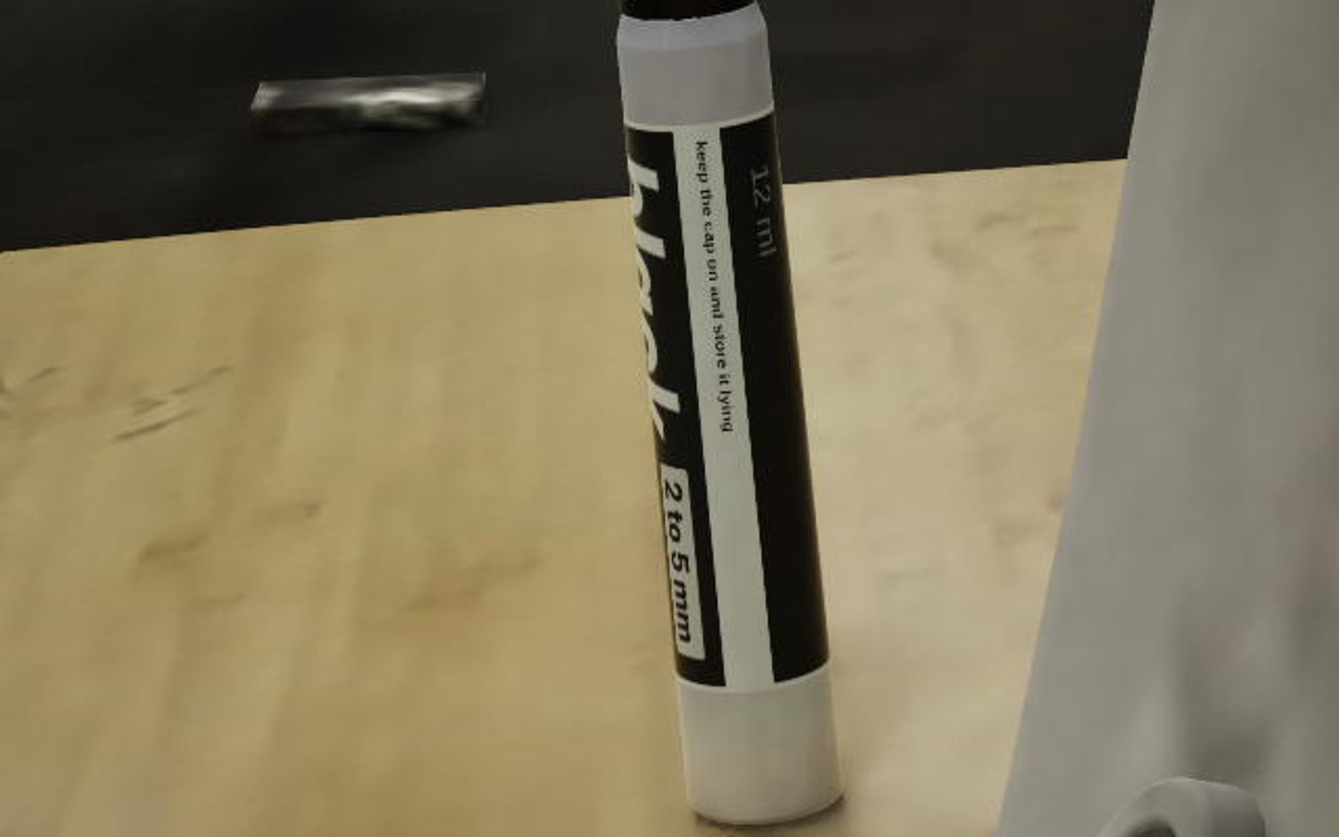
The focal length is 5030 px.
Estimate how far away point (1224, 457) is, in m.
0.240
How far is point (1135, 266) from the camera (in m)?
0.258
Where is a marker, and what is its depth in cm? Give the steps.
Location: (758, 563)
Edge pixels: (690, 19), (768, 822)
Size in pixels = sqrt((768 - 690)^2 + (822 - 19)^2) = 807 px
True size ≈ 9.2 cm
Depth = focal length * true size / size in pixels = 5030 * 9.2 / 807 = 57.3 cm
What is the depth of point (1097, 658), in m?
0.245
